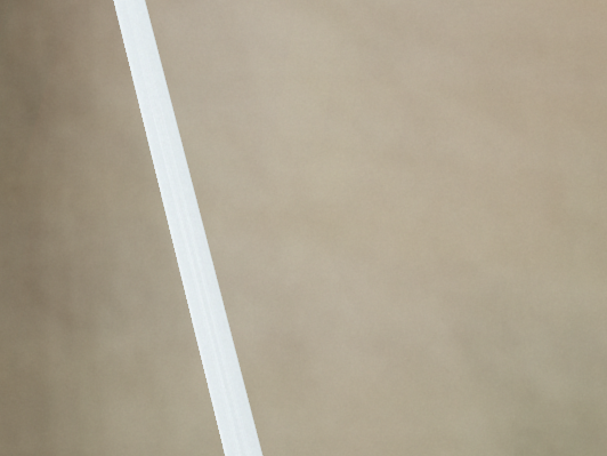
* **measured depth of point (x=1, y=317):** 0.264 meters
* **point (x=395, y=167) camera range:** 0.305 meters
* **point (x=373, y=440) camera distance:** 0.269 meters
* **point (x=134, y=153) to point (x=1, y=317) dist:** 0.044 meters
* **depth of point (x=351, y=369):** 0.276 meters
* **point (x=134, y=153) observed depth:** 0.291 meters
